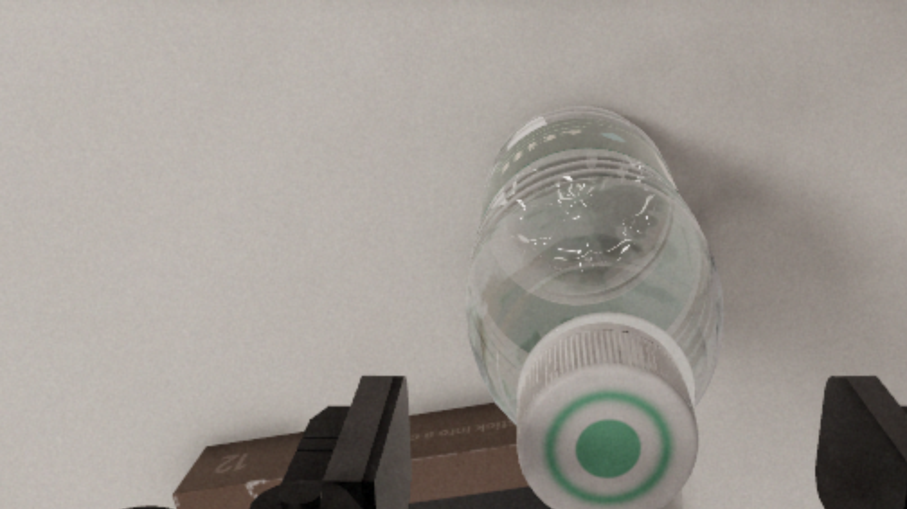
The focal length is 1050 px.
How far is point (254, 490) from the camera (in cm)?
34.1
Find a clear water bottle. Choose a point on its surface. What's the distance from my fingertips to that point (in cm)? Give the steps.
Where the fingertips would meet: at (615, 429), depth ≈ 17.2 cm
Clear water bottle: at (589, 168), depth ≈ 23.9 cm
Forward = object depth − fingertip depth = 23.9 − 17.2 = 6.7 cm
Right of the fingertips ≈ 0.0 cm
Down from the fingertips ≈ -5.5 cm
Total distance = √(forward² + right² + down²) = √(6.7² + 0.0² + (-5.5)²) = 8.7 cm
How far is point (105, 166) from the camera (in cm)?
33.6
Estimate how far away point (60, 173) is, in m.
0.337
